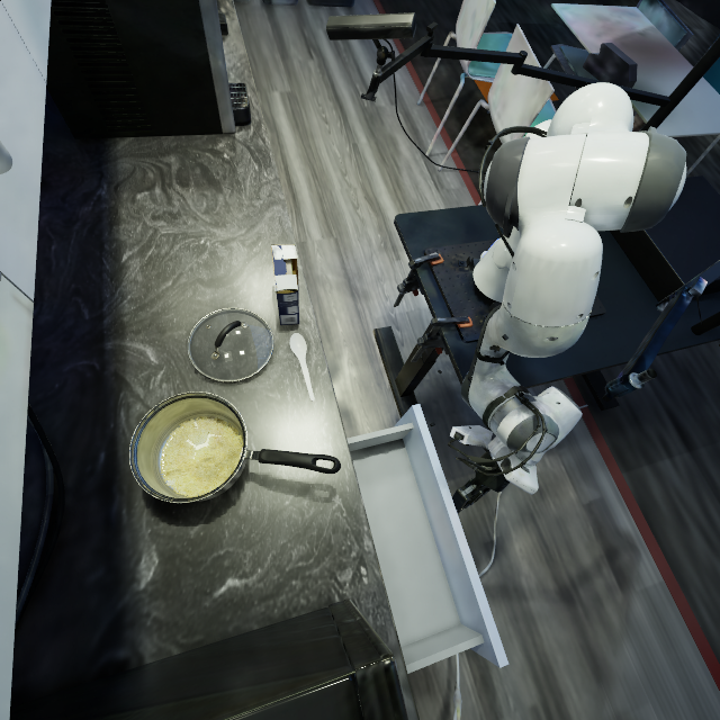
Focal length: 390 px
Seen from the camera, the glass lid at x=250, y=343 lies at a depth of 77.6 cm.
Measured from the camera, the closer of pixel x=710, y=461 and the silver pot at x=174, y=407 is the silver pot at x=174, y=407.
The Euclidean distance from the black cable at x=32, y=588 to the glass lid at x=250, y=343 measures 50.2 cm.
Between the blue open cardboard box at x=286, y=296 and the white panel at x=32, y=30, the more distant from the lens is the blue open cardboard box.
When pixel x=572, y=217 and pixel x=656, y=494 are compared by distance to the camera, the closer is pixel x=572, y=217.
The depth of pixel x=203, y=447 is 69.3 cm.
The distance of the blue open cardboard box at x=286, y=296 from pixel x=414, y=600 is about 67.7 cm.
